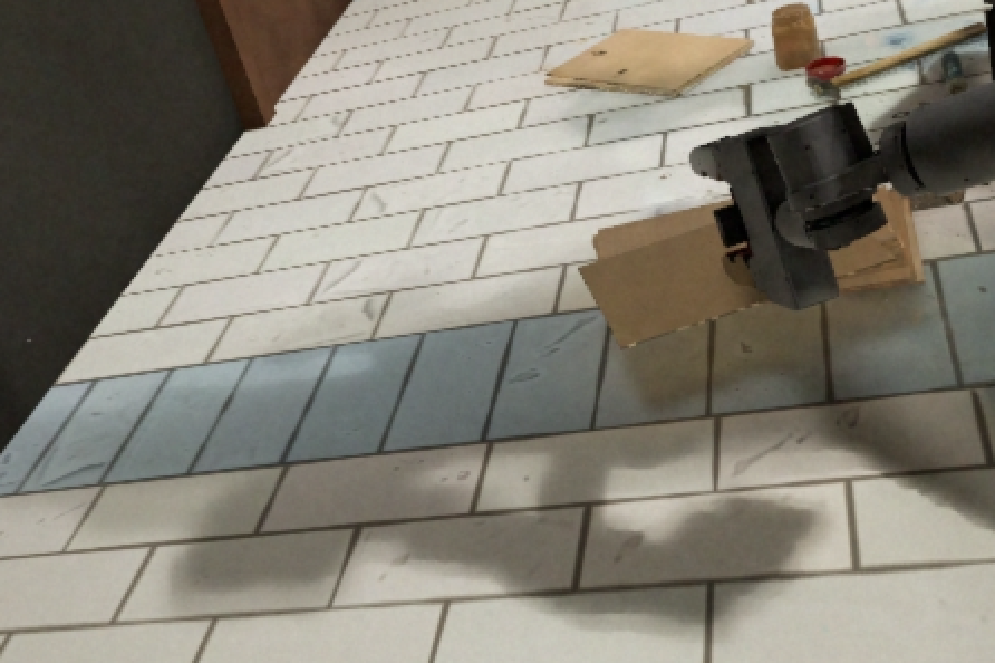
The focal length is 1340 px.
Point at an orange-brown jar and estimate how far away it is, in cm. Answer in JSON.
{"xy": [799, 45], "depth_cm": 220.8}
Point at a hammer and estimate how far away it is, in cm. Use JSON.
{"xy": [835, 94], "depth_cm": 207.7}
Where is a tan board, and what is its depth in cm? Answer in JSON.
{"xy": [634, 52], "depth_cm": 249.4}
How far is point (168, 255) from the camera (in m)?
2.349
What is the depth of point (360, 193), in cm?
233.6
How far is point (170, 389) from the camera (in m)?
1.915
